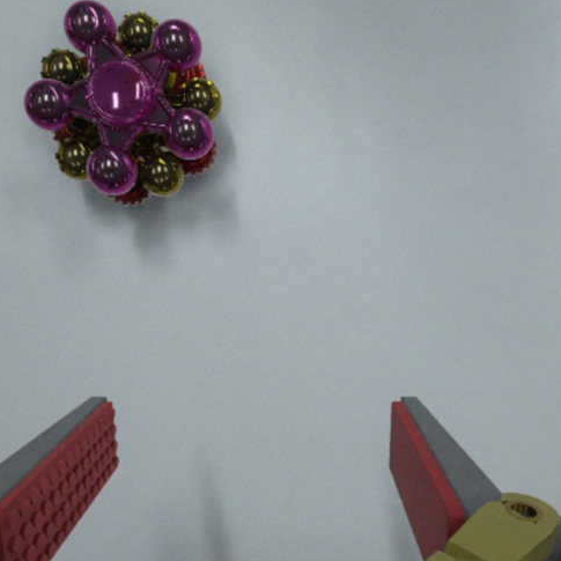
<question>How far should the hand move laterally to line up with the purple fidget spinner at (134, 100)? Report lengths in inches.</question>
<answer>Left 2.0 inches</answer>
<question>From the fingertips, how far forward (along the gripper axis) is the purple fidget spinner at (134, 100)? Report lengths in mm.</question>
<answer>52 millimetres</answer>
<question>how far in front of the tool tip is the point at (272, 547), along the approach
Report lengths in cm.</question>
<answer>7.3 centimetres</answer>
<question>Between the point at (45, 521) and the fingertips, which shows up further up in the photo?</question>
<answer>The fingertips</answer>
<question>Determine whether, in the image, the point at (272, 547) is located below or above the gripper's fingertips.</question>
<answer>Below</answer>
